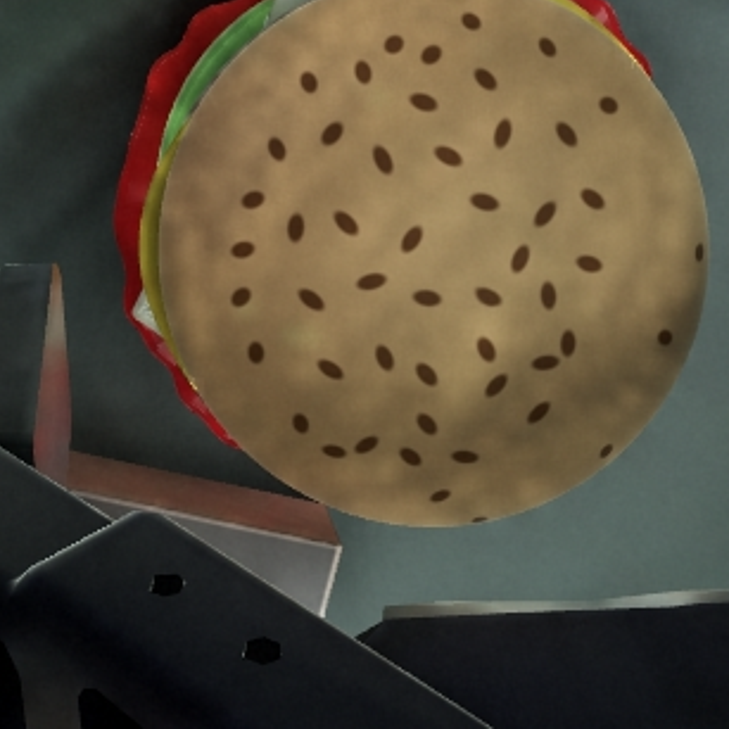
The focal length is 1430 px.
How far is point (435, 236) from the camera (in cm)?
15.3
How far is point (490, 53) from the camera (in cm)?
15.4
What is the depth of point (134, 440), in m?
0.228
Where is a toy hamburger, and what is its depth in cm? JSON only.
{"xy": [533, 222], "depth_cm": 15.3}
